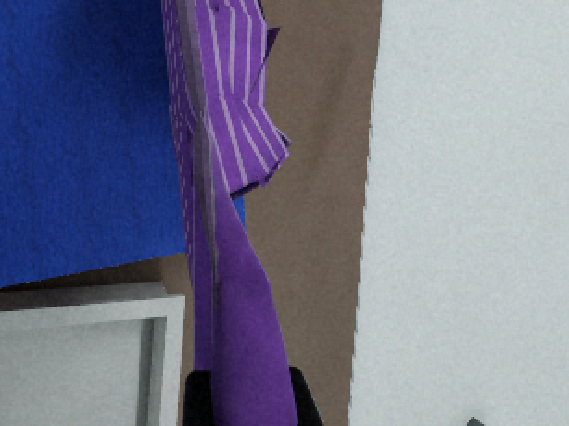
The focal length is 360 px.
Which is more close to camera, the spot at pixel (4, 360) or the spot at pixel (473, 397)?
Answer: The spot at pixel (4, 360).
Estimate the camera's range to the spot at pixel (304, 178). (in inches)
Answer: 24.4 inches.
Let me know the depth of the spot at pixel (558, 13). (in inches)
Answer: 33.8 inches.
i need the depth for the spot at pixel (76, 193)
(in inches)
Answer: 14.0 inches.
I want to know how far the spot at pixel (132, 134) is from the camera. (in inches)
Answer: 14.5 inches.
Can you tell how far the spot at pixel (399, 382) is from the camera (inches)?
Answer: 32.7 inches.
